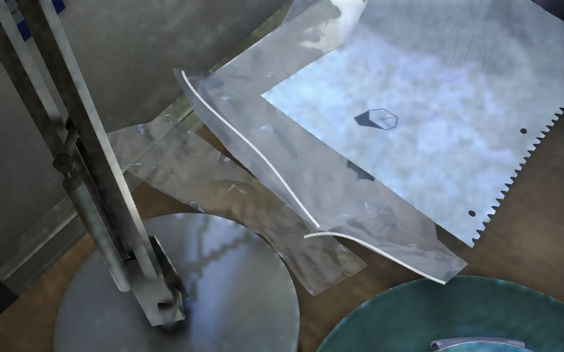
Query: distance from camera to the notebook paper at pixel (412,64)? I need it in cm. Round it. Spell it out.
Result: Fifty-five centimetres.
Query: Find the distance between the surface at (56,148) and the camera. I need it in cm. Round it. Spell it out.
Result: Twenty-seven centimetres.
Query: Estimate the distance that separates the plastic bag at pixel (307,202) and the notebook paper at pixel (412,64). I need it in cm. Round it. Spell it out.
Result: Eighteen centimetres.
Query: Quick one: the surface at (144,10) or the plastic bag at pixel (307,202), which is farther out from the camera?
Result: The surface at (144,10).
